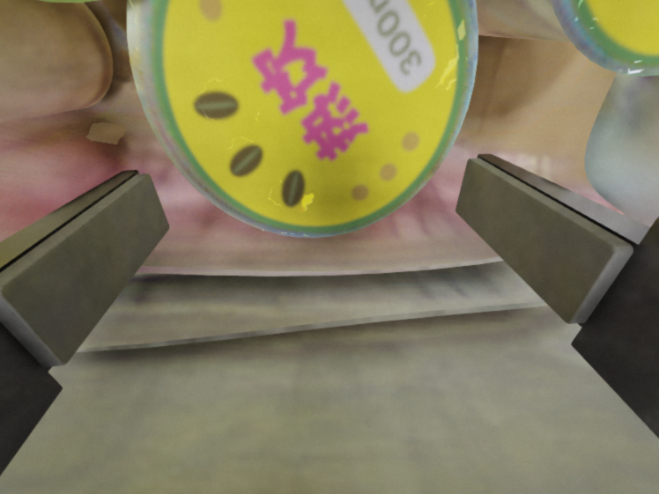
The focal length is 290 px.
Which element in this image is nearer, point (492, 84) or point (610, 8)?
point (610, 8)

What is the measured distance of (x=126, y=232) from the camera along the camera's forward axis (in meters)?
0.068

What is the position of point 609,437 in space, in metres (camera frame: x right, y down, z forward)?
(0.083, 0.057, 0.086)

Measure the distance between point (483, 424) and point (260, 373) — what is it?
7.0 centimetres

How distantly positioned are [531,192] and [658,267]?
2.6 cm

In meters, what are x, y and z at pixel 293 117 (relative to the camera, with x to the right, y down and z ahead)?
(-0.010, -0.036, 0.081)

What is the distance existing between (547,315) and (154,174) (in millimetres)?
205

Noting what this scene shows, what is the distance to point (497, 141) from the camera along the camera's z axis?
0.191 m

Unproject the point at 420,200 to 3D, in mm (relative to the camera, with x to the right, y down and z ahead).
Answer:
(48, -24, 150)

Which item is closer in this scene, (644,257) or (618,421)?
(644,257)

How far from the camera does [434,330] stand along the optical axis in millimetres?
117

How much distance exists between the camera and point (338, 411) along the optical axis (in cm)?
8.6

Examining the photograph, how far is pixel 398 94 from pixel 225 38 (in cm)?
4.7

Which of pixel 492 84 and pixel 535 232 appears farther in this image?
pixel 492 84

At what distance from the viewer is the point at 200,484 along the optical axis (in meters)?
0.069

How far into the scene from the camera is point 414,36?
7.4 cm

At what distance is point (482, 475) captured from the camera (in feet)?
0.247

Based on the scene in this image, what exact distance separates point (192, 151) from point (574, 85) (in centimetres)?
22.6

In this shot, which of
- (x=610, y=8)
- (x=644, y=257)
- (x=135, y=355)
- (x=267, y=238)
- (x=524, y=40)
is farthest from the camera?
(x=524, y=40)

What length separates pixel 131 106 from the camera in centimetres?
16.7

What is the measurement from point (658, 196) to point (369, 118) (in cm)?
20.5

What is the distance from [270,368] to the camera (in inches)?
3.80

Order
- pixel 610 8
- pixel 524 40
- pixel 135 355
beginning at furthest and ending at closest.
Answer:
pixel 524 40 > pixel 135 355 > pixel 610 8
